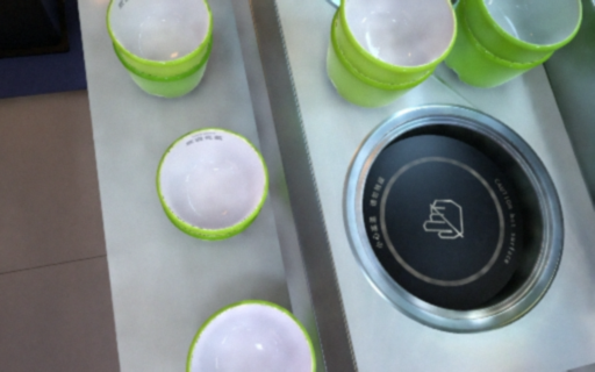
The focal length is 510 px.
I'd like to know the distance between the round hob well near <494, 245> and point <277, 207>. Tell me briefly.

Looks like 24.7 centimetres.

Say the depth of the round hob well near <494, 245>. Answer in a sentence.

I'd estimate 56.7 centimetres.

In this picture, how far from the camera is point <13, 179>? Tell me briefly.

Around 133.1 centimetres.

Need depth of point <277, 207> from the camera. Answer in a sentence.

Point <277, 207> sits about 57.8 centimetres away.

